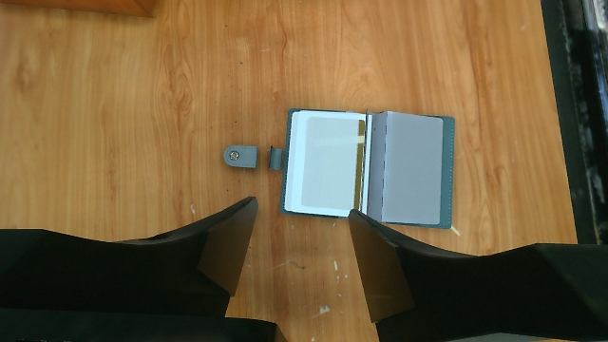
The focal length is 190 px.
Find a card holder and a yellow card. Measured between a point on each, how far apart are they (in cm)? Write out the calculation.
Card holder: pixel (422, 184), depth ≈ 17.0 cm
Yellow card: pixel (359, 149), depth ≈ 17.9 cm
Offset across the image ≈ 6.2 cm
Depth offset = 17.9 - 17.0 = 0.9 cm
Distance = √(offset across the image² + depth offset²) = √(6.2² + 0.9²) = 6.3 cm
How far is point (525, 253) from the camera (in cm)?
3.4
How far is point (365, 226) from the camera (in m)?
0.111
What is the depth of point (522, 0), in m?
0.186
